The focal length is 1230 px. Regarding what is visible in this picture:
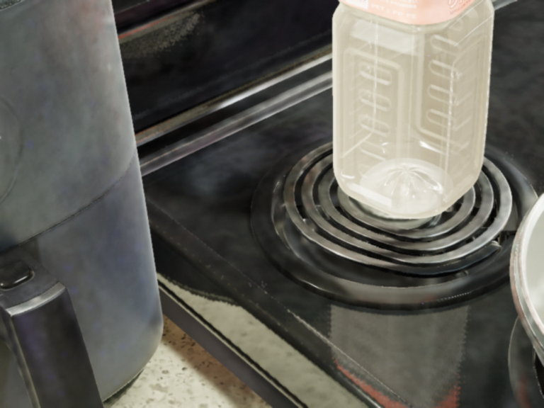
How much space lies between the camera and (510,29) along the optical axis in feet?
3.287

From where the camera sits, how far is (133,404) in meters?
0.755

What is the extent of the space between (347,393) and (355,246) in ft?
0.398

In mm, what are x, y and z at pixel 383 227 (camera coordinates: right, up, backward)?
(71, -15, -783)

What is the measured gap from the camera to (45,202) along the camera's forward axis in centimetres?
63.0

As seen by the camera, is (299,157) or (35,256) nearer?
(35,256)

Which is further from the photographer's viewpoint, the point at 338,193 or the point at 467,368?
the point at 338,193

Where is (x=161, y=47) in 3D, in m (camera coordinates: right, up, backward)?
(-0.076, 0.107, -0.845)

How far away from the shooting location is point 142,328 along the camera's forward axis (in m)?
0.736

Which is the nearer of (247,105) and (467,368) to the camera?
(467,368)

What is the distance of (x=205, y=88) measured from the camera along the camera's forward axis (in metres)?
0.891

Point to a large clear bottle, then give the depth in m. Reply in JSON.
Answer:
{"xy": [392, 152], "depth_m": 0.748}

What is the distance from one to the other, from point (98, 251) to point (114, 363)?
0.275 ft

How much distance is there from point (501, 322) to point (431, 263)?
0.058m

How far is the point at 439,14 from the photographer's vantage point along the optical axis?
0.682m

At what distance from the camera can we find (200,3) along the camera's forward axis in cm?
85.3

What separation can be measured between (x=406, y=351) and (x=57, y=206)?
0.218m

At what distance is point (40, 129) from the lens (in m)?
0.609
